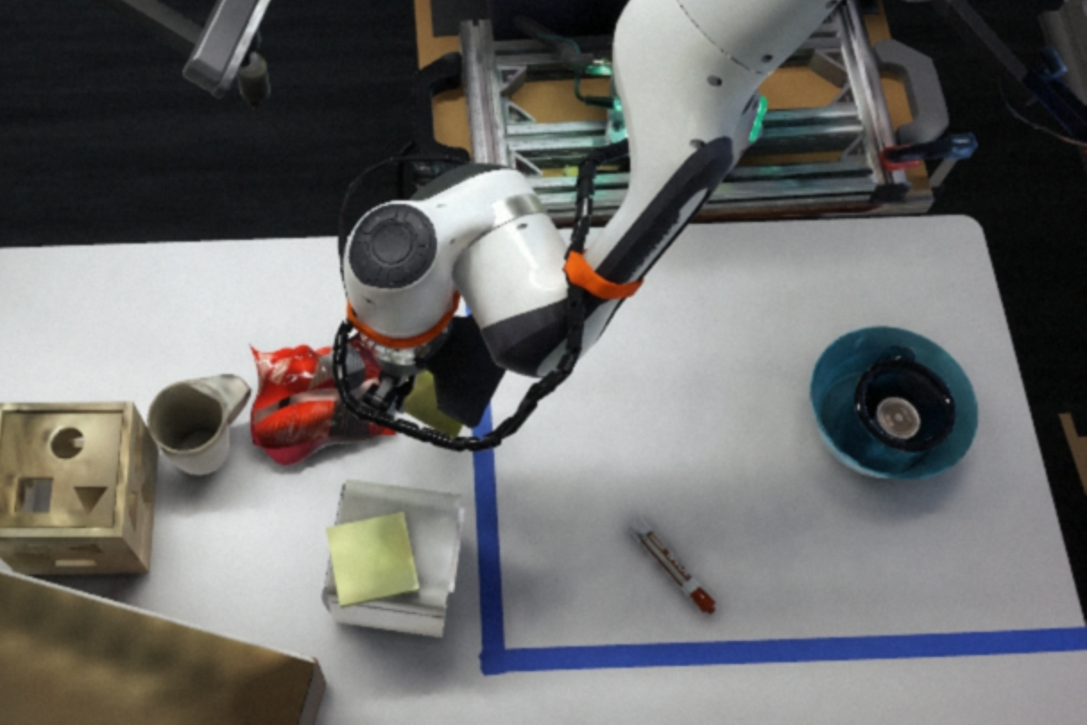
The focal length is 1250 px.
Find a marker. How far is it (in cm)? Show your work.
Location: (647, 541)
Edges: (634, 522), (694, 590)
Apparent span = √((694 - 634)² + (590 - 522)²) = 91 px
Physical span ≈ 9.2 cm
Depth = focal length × physical span / apparent span = 1250 × 9.2 / 91 = 126.4 cm
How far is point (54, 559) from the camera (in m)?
1.275
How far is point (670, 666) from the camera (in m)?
1.282
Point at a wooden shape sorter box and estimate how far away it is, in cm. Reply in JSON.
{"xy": [131, 557], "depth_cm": 127.1}
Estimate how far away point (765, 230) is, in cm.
149.6
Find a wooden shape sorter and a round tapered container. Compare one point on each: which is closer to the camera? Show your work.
Wooden shape sorter: pixel (17, 444), depth ≈ 124.6 cm
Round tapered container: pixel (188, 443), depth ≈ 138.5 cm
Depths: 124.6 < 138.5
Closer: wooden shape sorter
